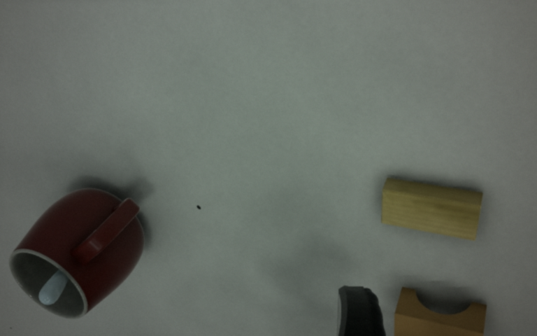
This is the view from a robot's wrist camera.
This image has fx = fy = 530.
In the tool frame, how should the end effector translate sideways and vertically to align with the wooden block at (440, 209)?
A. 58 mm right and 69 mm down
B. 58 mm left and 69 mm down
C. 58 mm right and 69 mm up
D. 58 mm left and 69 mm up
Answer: A.
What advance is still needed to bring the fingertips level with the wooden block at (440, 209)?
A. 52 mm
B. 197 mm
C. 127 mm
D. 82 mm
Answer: B.
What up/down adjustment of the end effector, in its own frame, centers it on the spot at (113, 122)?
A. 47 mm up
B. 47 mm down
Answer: B.
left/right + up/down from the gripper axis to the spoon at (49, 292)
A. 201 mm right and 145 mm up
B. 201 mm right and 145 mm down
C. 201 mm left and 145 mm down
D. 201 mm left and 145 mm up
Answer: C.
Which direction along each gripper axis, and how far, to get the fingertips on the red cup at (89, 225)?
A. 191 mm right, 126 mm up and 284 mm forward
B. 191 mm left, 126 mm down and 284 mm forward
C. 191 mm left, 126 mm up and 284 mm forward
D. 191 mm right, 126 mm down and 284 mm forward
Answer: B.
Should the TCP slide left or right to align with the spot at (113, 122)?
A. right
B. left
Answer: B.
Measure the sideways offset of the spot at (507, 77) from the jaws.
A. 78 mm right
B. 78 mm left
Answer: A.
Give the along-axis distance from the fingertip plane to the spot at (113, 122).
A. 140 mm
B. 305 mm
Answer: B.
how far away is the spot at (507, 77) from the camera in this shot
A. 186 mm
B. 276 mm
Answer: B.
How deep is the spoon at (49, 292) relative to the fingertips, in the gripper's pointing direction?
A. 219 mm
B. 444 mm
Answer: A.
